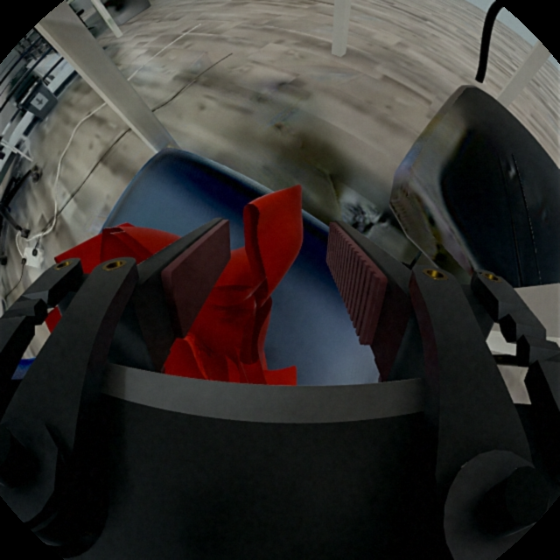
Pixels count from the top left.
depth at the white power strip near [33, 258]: 77 cm
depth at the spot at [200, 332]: 12 cm
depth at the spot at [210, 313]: 12 cm
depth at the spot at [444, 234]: 24 cm
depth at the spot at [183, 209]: 25 cm
